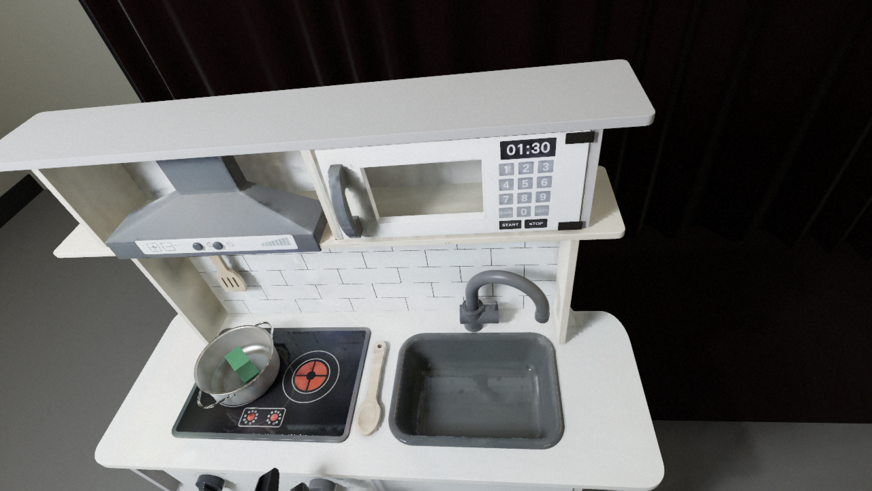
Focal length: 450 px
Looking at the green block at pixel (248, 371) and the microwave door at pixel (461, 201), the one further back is the green block.
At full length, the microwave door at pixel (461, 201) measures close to 26 centimetres.
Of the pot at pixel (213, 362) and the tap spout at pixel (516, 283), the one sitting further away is the pot.
